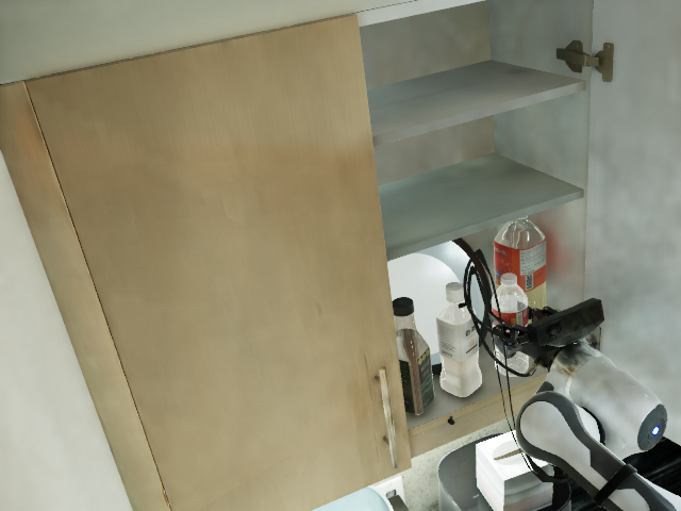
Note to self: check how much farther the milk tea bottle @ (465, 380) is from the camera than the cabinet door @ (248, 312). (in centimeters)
Looks like 27.5 cm.
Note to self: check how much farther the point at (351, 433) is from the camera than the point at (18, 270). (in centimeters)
Looks like 49.1 cm.
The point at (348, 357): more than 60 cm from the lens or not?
yes
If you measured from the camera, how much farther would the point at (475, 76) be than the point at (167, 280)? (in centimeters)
About 30.7 cm.
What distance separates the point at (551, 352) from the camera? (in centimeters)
112.0 cm or so.
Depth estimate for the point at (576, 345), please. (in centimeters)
Estimated at 110.0 cm.
